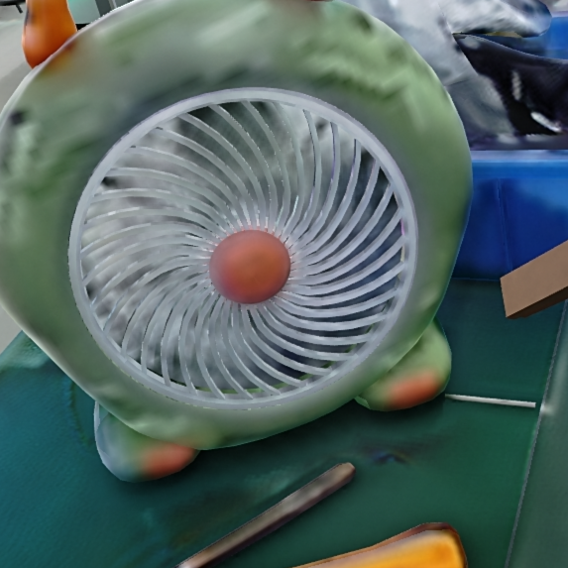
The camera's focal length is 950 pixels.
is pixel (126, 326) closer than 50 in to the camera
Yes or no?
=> Yes
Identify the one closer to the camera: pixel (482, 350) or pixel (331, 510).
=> Pixel (331, 510)
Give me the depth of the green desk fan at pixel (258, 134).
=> 20.1 in
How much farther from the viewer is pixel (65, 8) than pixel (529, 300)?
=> 7.9 in
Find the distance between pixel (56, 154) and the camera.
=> 18.9 in
